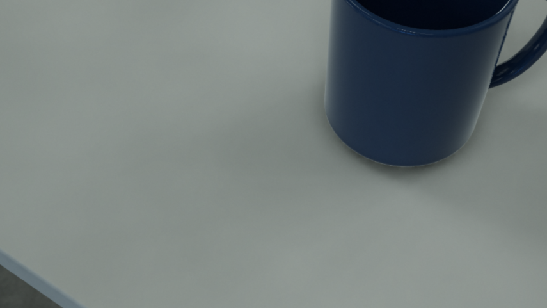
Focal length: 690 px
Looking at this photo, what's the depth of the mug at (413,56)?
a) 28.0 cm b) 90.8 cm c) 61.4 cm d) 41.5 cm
a) 28.0 cm
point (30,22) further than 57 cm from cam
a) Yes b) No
b) No
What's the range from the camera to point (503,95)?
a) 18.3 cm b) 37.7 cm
b) 37.7 cm
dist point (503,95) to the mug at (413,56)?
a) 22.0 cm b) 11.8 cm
b) 11.8 cm
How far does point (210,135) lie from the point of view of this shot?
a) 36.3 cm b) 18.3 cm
a) 36.3 cm
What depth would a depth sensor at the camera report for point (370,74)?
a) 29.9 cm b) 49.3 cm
a) 29.9 cm
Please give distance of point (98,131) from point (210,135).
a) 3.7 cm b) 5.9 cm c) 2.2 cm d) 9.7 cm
b) 5.9 cm
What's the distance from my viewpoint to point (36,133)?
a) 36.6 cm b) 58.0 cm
a) 36.6 cm
